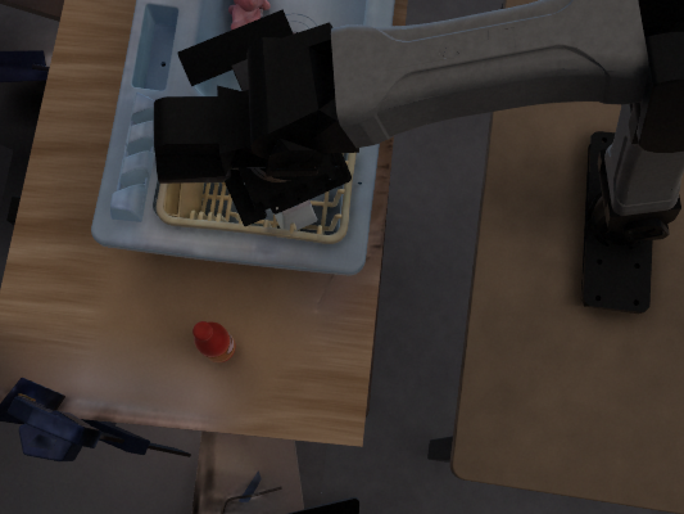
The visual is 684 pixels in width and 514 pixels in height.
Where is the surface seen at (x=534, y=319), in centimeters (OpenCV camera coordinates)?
(20.8, 6.7, 87.3)

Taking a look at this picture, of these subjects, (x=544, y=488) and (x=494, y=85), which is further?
(x=544, y=488)

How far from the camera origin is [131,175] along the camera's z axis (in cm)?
77.7

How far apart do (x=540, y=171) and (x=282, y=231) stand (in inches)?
12.74

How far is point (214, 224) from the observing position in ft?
2.533

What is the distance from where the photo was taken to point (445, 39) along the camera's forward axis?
478 millimetres

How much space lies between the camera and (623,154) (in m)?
0.642

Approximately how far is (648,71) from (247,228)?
422mm

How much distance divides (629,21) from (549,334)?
0.474 meters

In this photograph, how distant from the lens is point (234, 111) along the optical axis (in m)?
0.552

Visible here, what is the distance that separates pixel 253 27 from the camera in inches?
25.04

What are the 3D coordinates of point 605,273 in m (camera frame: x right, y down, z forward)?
(0.281, 0.017, 0.863)

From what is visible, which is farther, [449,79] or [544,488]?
[544,488]

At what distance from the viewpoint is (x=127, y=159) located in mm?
775

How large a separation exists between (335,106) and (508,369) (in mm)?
466

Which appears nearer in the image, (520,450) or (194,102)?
(194,102)

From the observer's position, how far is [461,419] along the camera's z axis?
848mm
